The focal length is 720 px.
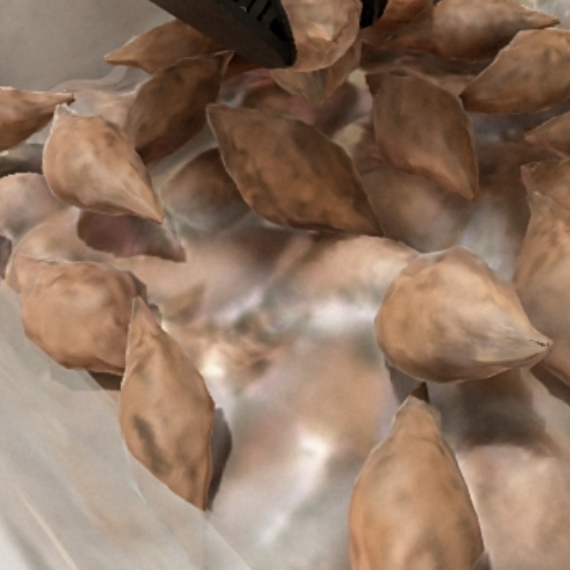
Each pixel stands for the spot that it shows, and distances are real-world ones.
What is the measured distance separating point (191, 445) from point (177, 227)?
0.250 feet

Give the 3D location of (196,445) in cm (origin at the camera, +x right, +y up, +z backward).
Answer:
(-1.6, -3.0, -13.9)

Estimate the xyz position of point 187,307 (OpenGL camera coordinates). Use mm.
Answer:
(-24, -5, -179)

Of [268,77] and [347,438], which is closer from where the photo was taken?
[347,438]

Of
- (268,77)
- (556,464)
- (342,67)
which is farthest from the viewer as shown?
(268,77)

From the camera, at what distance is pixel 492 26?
0.211 meters

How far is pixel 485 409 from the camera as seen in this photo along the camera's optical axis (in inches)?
5.77

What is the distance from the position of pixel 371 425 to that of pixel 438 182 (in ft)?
0.221

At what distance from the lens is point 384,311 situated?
13.4 centimetres

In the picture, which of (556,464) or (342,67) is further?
(342,67)

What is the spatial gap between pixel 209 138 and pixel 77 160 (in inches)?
1.91

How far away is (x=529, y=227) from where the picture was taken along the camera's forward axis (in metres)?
0.154

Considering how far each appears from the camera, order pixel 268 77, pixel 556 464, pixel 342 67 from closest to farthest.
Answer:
pixel 556 464
pixel 342 67
pixel 268 77

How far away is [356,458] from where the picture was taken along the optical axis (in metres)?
0.146

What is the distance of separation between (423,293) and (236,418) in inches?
2.13

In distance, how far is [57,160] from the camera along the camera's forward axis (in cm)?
18.5

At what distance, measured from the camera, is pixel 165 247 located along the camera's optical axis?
0.193 metres

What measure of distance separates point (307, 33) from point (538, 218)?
0.206 feet

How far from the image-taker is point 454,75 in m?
0.222

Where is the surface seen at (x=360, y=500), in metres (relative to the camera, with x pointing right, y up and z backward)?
(0.012, -0.035, -0.119)

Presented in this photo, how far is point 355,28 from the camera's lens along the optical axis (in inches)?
5.81
